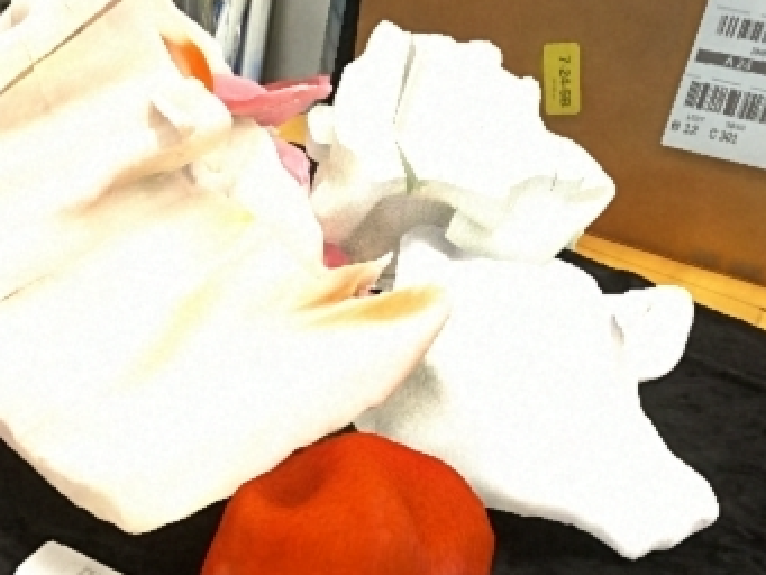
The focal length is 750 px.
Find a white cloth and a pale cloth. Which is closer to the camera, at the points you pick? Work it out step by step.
White cloth: at (517, 176), depth ≈ 36.3 cm
Pale cloth: at (7, 241), depth ≈ 27.6 cm
Depths: 27.6 < 36.3
Closer: pale cloth
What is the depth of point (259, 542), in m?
0.19
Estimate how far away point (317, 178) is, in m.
0.38
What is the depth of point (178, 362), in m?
0.25
